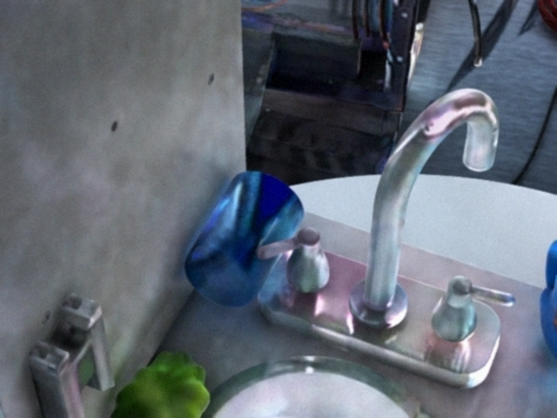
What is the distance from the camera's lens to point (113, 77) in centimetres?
59.9

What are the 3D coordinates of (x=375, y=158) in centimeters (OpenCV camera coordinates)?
(19.6, -10.1, 247.1)

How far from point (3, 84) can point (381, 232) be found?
0.287 m

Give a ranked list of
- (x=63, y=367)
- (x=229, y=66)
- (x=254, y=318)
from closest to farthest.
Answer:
1. (x=63, y=367)
2. (x=229, y=66)
3. (x=254, y=318)

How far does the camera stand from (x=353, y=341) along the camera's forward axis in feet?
2.532

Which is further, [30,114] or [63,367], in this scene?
[63,367]

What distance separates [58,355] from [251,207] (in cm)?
21.3

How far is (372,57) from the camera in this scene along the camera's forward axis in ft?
8.203

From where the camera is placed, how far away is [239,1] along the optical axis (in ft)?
2.399

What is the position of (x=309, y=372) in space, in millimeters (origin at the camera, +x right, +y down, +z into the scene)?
(19, 103, 769)

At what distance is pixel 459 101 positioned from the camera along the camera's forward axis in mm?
697

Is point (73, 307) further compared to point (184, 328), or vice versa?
point (184, 328)

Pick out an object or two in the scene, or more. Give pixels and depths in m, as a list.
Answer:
- dark box (314, 57): 2.432 m
- dark equipment (397, 67): 2.376 m

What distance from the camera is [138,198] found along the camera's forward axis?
677 mm

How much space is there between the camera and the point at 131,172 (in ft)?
2.155

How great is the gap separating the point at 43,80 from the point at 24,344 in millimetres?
140

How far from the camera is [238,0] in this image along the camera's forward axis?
729 millimetres

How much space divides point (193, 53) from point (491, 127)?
18.6 cm
